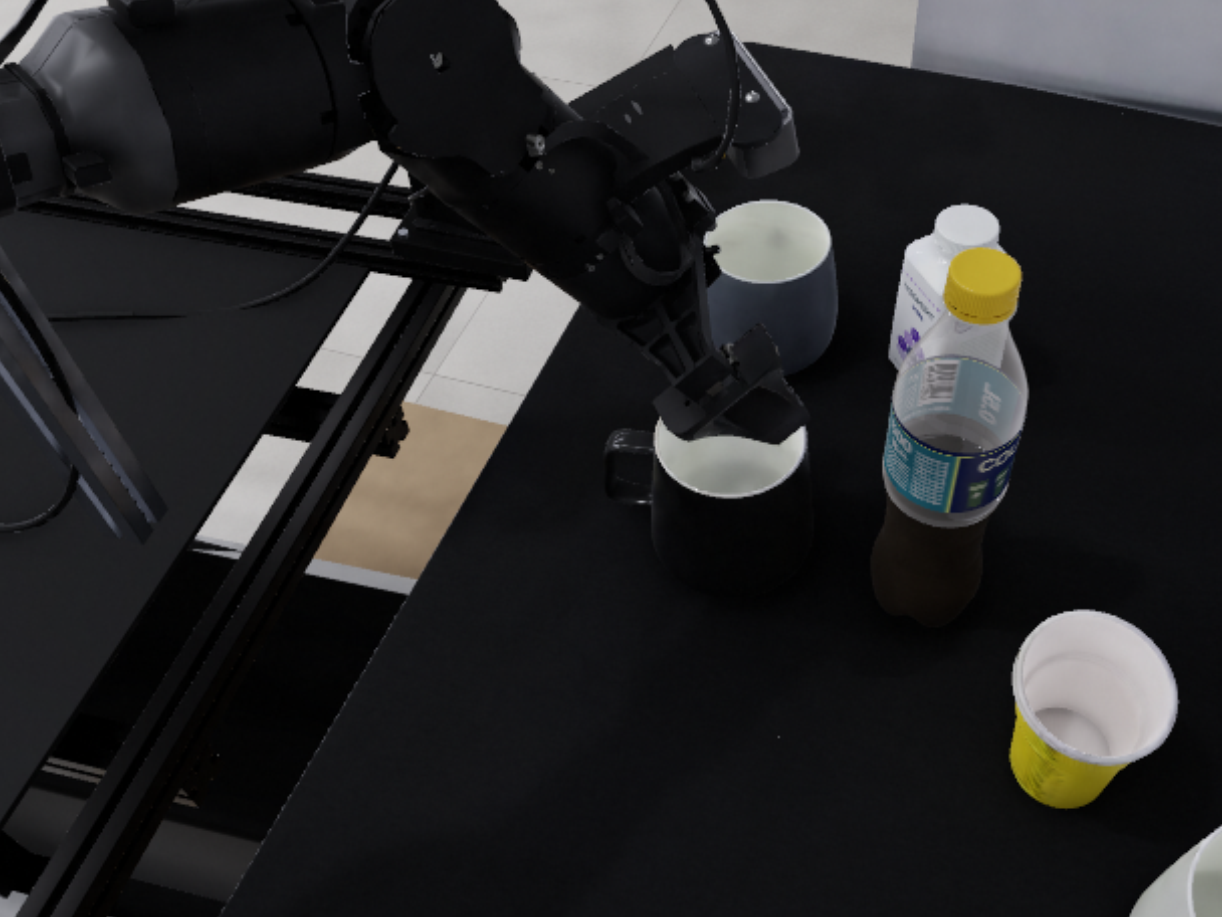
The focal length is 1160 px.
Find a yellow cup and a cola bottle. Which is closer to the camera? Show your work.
Yellow cup: pixel (1090, 680), depth ≈ 58.3 cm
Cola bottle: pixel (935, 403), depth ≈ 51.3 cm
Comparison: 51.3 < 58.3
Closer to the camera: cola bottle
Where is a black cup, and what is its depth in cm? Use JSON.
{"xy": [724, 501], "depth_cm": 59.8}
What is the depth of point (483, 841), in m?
0.572
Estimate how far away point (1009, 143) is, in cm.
94.4
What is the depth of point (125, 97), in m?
0.309
